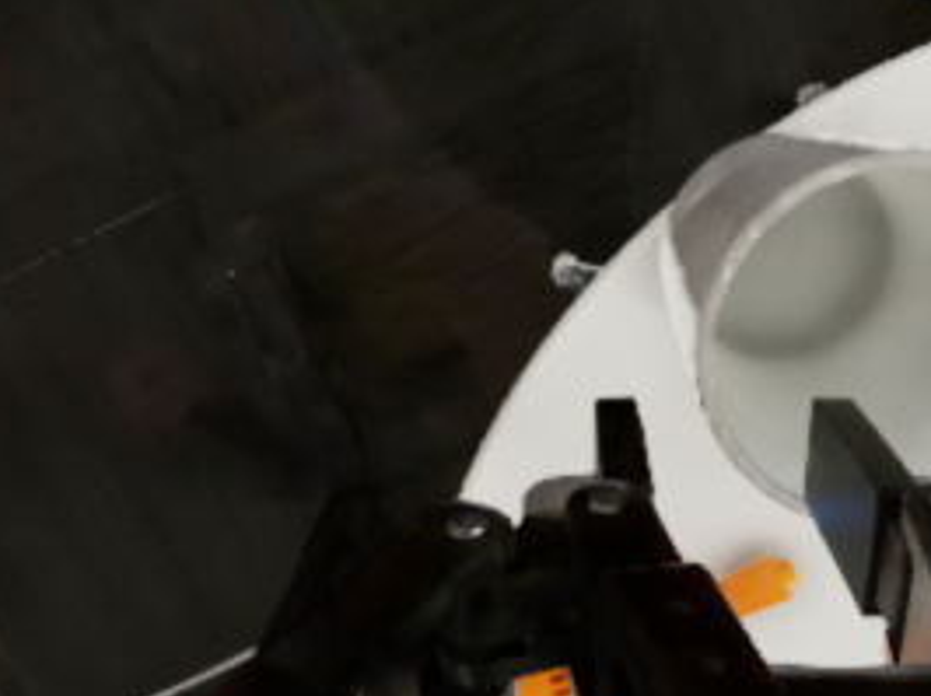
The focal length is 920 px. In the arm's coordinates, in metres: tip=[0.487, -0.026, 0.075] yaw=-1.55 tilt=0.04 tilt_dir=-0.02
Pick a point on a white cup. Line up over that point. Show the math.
White cup: pixel (904, 243)
Where the gripper would land: (641, 260)
Error right in the image ≈ 0.083 m
Error up in the image ≈ 0.012 m
Image right, in the arm's axes = (cos(yaw), sin(yaw)) = (cos(-1.55), sin(-1.55)) = (0.021, -1.000)
Image up, in the arm's axes = (-sin(yaw), cos(yaw)) = (1.000, 0.021)
Move = error right × image right + error up × image up = 0.083 × (0.021, -1.000) + 0.012 × (1.000, 0.021) = (0.014, -0.083) m
New position = tip + move = (0.487, -0.026) + (0.014, -0.083) = (0.501, -0.109) m
Length of the move = √(0.014² + (-0.083)²) = 0.084 m
Lined up to begin with (within 0.02 m)? 0.084 ≥ 0.02, so no
